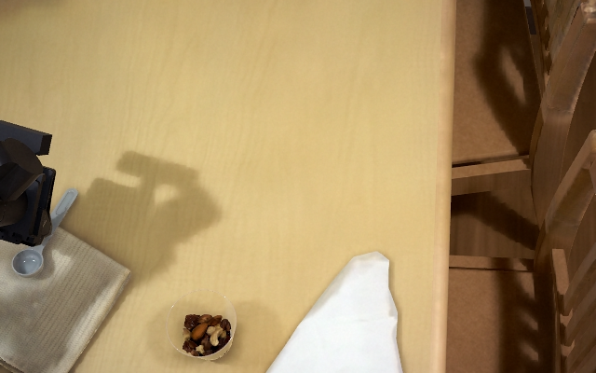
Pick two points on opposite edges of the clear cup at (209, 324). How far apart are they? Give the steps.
Real span ≈ 9.0 cm
Endpoints: (167, 316), (235, 330)
Span in the image = sqrt((235 - 167)^2 + (330 - 316)^2) = 69 px
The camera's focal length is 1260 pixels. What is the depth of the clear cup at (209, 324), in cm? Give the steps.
Depth = focal length * real span / span in the image = 1260 * 9.0 / 69 = 164.3 cm
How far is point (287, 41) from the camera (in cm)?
178.9
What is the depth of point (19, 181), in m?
1.447
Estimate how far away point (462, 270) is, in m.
1.954
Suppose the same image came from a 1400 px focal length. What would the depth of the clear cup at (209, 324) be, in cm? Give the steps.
Depth = focal length * real span / span in the image = 1400 * 9.0 / 69 = 182.6 cm
